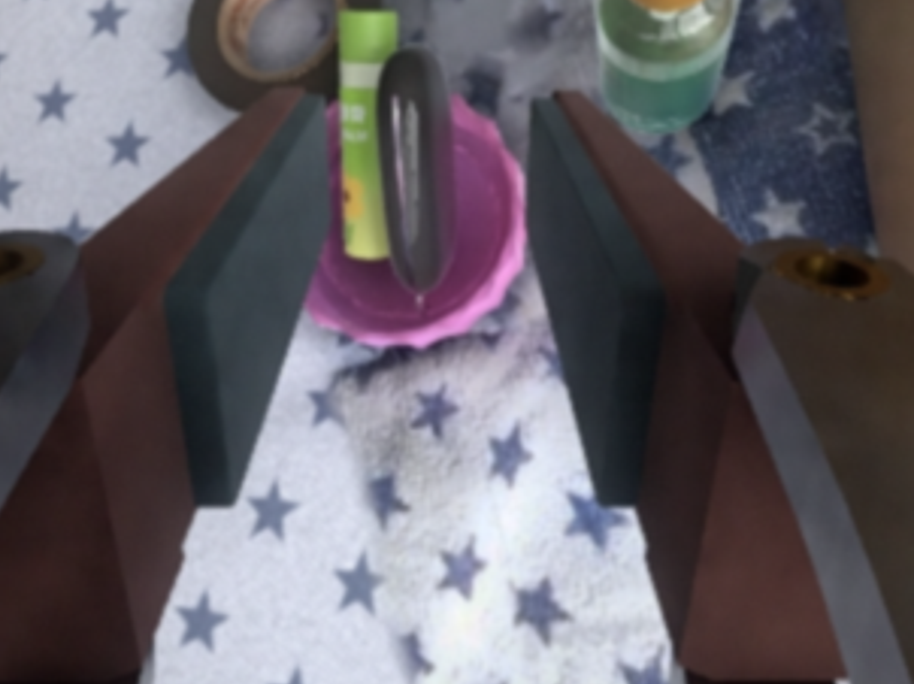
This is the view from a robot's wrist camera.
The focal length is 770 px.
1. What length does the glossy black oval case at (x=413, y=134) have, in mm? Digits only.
61
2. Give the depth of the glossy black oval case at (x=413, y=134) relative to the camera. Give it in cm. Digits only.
17.4
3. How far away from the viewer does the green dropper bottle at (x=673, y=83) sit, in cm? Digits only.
17.0
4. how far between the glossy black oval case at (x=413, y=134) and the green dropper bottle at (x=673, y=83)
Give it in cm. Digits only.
5.9
